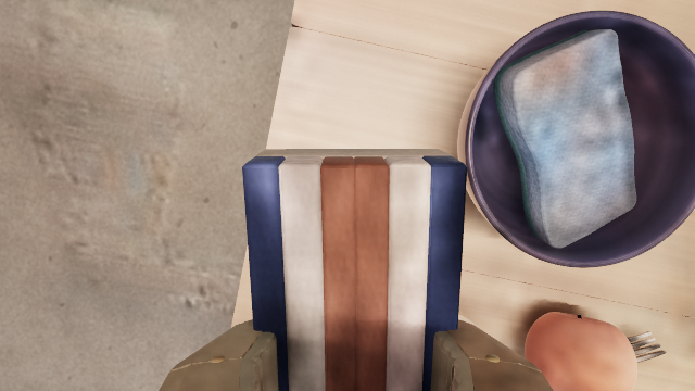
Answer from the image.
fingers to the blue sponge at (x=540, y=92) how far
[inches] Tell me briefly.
That's about 6.4 in.
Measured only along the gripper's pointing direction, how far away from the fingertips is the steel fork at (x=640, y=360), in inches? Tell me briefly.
Approx. 6.2 in.
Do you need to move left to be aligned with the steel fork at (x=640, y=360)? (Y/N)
N
